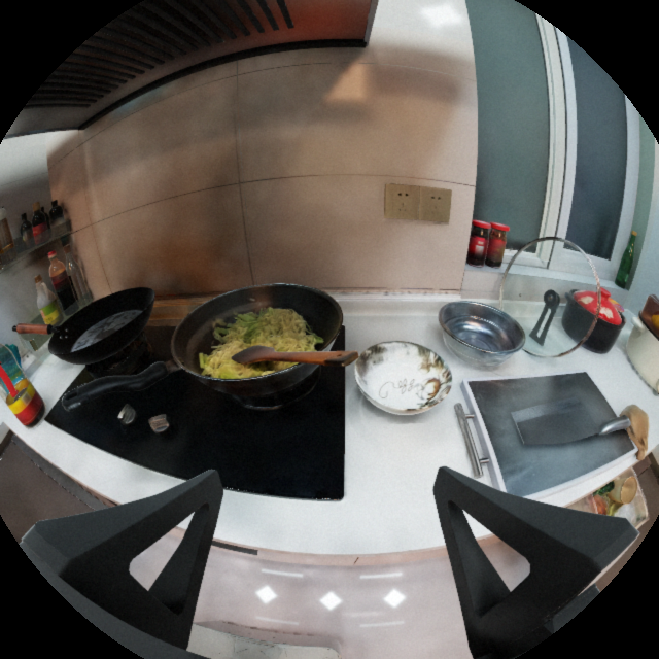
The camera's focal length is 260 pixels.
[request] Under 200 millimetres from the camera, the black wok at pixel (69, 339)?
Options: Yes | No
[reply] No
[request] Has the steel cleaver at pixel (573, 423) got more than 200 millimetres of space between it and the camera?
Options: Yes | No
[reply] Yes
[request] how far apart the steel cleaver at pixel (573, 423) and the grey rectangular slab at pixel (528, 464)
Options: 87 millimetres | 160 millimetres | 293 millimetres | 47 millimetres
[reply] 160 millimetres
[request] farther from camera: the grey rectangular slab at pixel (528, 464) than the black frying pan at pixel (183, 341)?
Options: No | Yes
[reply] No
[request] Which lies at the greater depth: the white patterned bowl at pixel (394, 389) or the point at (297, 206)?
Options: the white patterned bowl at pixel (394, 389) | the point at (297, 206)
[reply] the point at (297, 206)
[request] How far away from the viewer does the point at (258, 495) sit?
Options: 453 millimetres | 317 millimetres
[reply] 317 millimetres
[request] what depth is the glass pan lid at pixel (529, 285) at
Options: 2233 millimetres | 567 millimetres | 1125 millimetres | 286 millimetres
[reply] 567 millimetres
